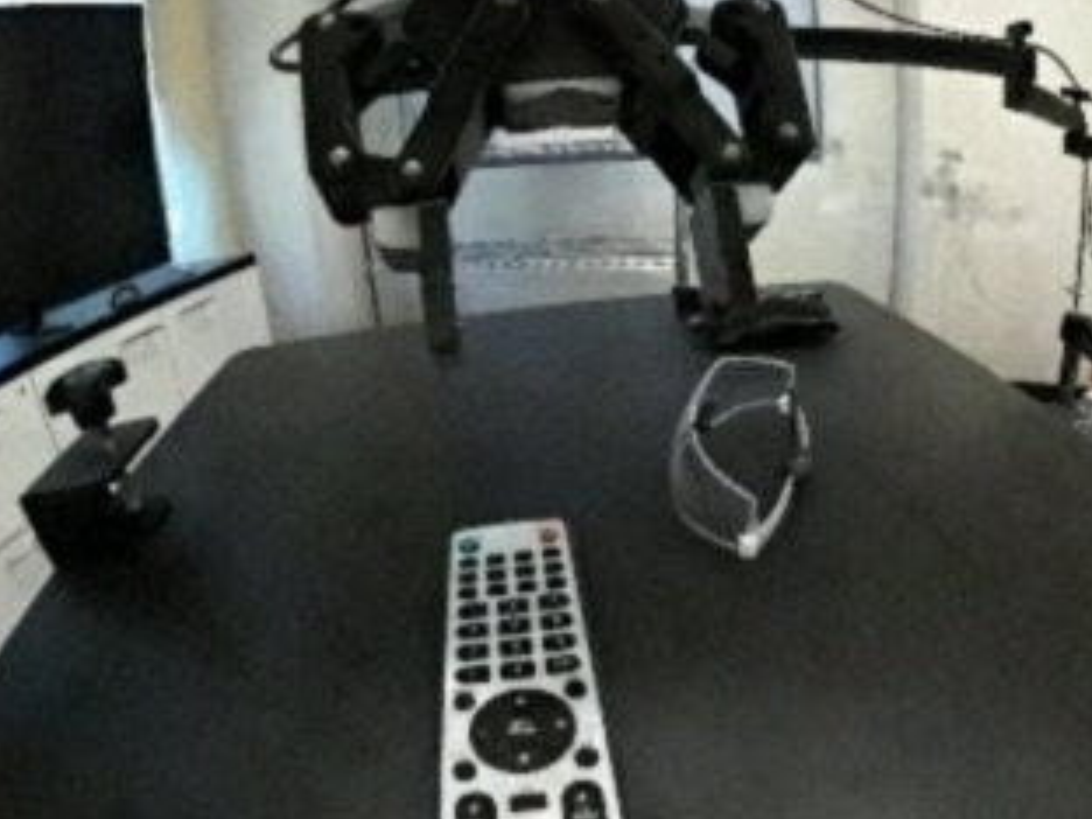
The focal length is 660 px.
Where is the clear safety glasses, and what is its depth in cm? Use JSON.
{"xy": [743, 376], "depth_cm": 36.3}
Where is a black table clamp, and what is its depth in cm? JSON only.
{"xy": [78, 393], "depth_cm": 27.0}
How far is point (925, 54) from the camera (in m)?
0.39
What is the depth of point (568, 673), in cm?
19.0
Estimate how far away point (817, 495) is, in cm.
29.4
